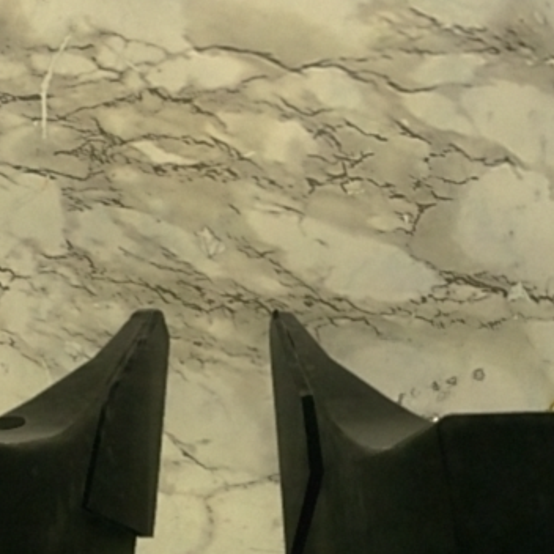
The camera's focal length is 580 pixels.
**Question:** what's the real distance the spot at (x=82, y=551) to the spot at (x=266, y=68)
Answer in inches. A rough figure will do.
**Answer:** 7in

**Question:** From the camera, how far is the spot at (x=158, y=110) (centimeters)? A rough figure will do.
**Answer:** 20cm

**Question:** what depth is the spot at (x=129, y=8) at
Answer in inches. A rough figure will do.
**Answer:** 7in

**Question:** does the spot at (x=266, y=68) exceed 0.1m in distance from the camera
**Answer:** yes

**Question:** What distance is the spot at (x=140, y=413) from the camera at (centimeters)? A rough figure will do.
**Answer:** 11cm

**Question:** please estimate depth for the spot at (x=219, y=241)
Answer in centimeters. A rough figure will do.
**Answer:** 21cm

